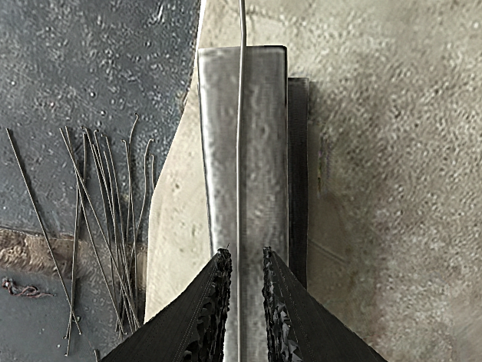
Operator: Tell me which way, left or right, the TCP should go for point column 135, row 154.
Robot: left
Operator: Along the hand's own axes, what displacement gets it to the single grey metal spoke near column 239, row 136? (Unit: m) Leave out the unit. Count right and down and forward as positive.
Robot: -0.003, -0.049, 0.014
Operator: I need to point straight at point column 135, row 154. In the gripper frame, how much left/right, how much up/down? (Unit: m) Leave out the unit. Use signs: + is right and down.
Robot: -0.128, 0.012
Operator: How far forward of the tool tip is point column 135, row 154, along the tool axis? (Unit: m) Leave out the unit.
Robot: 0.180
